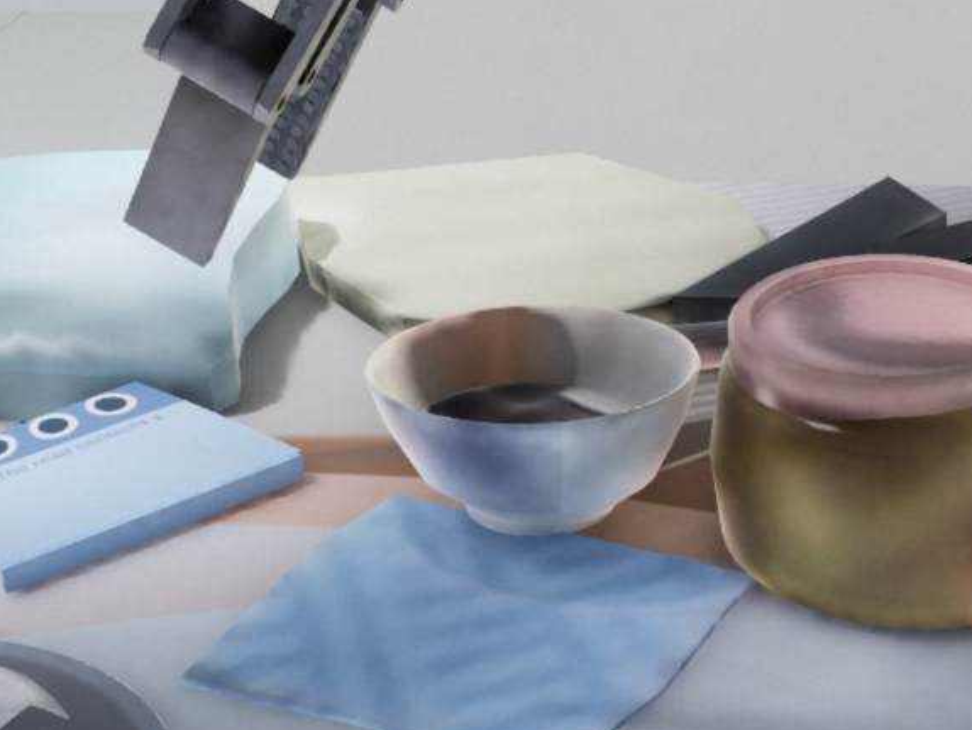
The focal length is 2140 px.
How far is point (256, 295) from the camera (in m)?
0.838
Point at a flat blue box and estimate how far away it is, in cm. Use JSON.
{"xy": [92, 505], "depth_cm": 68.7}
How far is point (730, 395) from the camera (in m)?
0.637
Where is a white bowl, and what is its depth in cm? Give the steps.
Pixel: (569, 439)
Edge pixels: (383, 420), (684, 420)
Size in pixels = 684 - 383 = 301 px
Physical size ≈ 9.2 cm
Depth = focal length × physical size / size in pixels = 2140 × 9.2 / 301 = 65.4 cm
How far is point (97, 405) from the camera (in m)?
0.744
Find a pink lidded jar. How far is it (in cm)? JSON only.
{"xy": [844, 512], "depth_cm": 60.8}
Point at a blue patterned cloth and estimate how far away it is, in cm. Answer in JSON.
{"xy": [380, 615], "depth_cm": 63.8}
